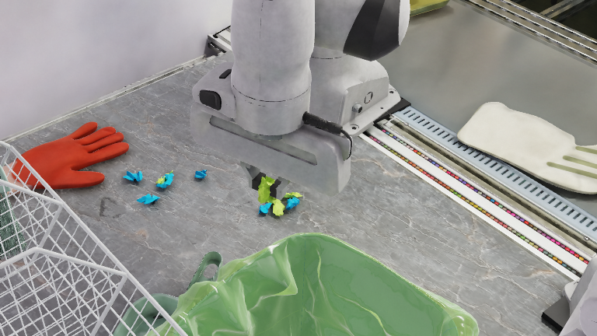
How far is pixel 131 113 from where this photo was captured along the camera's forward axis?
1287 mm

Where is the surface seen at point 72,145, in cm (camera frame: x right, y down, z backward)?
(-35.0, -3.4, -117.9)

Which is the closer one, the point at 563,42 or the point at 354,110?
the point at 354,110

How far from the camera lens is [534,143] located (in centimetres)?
124.9

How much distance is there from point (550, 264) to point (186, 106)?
0.644 metres

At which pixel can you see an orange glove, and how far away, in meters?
(89, 148), 1.185 meters

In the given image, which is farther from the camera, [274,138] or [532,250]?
[532,250]

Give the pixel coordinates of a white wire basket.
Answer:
(136, 283)

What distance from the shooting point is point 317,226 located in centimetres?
109.6

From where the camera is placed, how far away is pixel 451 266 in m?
1.048

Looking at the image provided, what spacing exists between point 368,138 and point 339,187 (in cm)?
42.2

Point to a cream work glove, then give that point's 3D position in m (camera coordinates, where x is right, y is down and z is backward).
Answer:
(541,140), at (0.401, -0.046, -1.256)

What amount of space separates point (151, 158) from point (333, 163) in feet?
1.485

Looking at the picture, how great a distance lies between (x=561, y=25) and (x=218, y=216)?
0.898 meters

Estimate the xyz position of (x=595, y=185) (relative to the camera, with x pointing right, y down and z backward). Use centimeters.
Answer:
(45.9, 2.7, -117.4)

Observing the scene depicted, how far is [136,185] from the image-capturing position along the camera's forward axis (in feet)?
3.768

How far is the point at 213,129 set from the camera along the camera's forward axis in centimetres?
90.0

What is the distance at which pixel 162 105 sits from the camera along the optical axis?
51.50 inches

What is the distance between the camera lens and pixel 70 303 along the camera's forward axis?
3.187 ft

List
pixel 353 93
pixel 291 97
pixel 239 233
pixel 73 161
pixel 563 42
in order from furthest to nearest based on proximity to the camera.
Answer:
pixel 563 42, pixel 353 93, pixel 73 161, pixel 239 233, pixel 291 97
